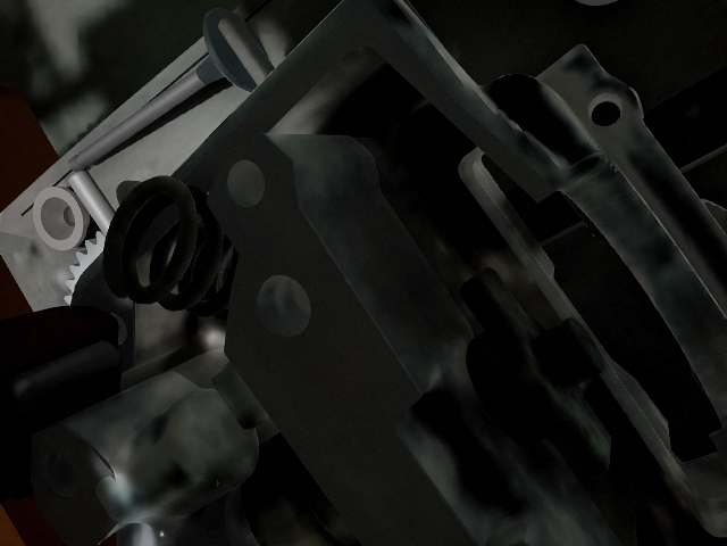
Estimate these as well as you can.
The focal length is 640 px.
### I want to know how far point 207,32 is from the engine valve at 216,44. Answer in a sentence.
A string stretched from point 207,32 to the engine valve at 216,44 would measure 0.004m.

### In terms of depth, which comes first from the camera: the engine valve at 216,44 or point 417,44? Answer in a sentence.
From the camera's viewpoint, the closer of the engine valve at 216,44 and point 417,44 is point 417,44.

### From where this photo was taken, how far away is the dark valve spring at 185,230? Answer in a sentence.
By my estimate, the dark valve spring at 185,230 is 0.105m from the camera.

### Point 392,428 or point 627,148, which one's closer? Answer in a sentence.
Weighing point 627,148 against point 392,428 for camera distance, the nearer is point 392,428.

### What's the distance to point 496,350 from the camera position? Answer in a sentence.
Measured from the camera, point 496,350 is 0.091m away.

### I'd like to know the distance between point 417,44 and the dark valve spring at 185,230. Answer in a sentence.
The segment joining point 417,44 and the dark valve spring at 185,230 has a length of 0.047m.

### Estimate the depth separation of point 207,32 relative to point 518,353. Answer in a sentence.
The camera's distance to point 207,32 is greater than its distance to point 518,353 by 0.073m.

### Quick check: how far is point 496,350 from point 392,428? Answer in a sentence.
From point 496,350 to point 392,428 it is 0.021m.

